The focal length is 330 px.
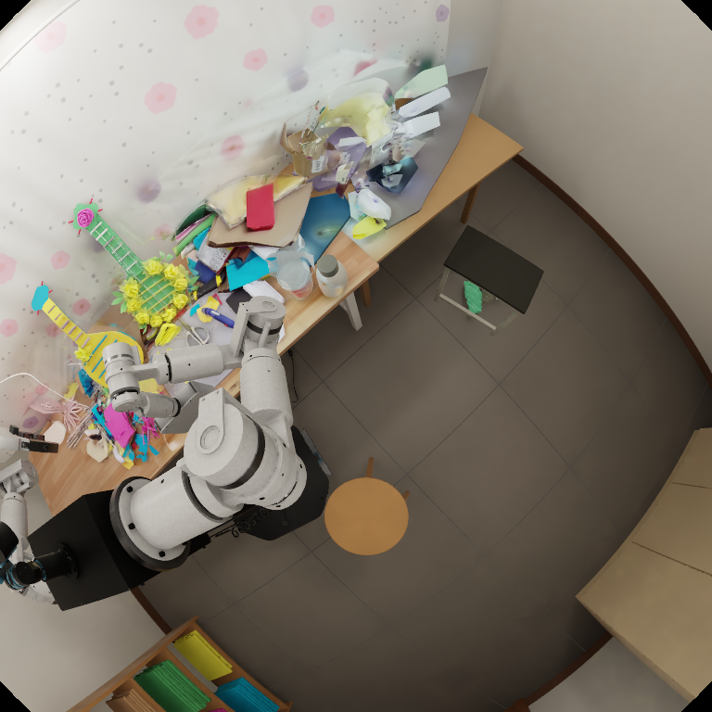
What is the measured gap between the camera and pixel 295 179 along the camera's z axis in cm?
102.3

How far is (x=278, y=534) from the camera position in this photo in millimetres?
1340

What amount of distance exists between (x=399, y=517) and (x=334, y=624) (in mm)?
1000

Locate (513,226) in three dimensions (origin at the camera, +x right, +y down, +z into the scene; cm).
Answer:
(97.6, -80.3, 179.9)

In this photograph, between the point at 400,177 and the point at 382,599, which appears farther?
the point at 382,599

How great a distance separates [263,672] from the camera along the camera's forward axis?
4.545 feet

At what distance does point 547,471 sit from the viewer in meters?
1.512

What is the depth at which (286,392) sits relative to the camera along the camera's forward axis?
1.990 ft

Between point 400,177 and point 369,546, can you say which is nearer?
point 400,177

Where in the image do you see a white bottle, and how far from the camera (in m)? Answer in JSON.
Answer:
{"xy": [326, 269], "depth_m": 0.879}

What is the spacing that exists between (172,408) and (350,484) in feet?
2.442

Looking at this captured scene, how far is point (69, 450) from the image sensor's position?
3.318ft

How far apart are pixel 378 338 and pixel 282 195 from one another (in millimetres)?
940

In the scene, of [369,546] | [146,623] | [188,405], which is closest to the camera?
[188,405]

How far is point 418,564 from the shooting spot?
1486 millimetres

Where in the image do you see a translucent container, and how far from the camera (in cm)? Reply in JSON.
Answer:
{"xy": [298, 275], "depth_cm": 91.0}

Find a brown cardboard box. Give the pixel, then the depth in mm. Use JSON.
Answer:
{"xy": [299, 147], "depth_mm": 1081}

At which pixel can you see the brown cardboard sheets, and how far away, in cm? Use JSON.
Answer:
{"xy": [291, 209], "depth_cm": 98.2}

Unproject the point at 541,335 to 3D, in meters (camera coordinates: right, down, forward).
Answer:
(1.039, -0.117, 1.658)

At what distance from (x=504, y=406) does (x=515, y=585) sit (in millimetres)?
1045

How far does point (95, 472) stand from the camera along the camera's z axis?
0.981 metres

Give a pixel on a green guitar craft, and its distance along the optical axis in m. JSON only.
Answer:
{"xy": [148, 299], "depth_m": 0.977}
